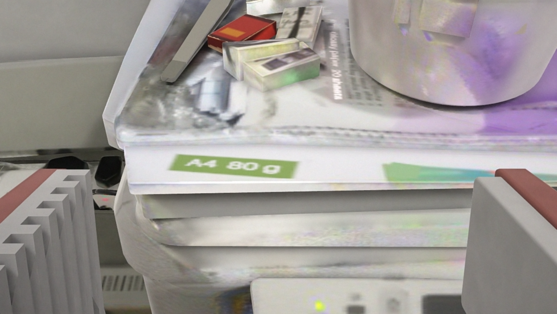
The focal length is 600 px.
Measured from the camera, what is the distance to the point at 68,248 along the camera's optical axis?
65mm

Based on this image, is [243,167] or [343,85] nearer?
[243,167]

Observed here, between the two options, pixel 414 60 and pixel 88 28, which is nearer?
pixel 414 60

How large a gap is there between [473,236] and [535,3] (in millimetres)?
182

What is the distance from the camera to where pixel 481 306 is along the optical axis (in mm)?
71

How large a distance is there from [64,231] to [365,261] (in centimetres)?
24.1

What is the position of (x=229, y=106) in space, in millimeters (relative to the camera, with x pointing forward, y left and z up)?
(267, 22, 23)

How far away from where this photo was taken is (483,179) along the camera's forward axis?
0.072 metres

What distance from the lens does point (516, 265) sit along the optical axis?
2.39 inches

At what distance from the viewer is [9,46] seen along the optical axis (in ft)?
2.399

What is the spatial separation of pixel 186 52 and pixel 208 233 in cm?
8.9

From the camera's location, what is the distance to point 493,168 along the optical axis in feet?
0.835

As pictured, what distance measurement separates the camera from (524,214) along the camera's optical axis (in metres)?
0.062

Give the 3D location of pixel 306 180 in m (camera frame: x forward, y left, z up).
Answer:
(0.246, -0.012, -0.010)

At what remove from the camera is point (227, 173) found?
0.248m

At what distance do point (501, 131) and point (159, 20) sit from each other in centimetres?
19.1

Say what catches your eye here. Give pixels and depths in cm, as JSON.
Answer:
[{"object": "grey tweezers", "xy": [179, 62], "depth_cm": 28.8}, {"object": "small rectangular block", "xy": [308, 68], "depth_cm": 27.8}, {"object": "white paper pack", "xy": [443, 172], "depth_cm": 25.2}]

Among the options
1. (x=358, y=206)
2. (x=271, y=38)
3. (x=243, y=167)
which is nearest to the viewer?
(x=243, y=167)
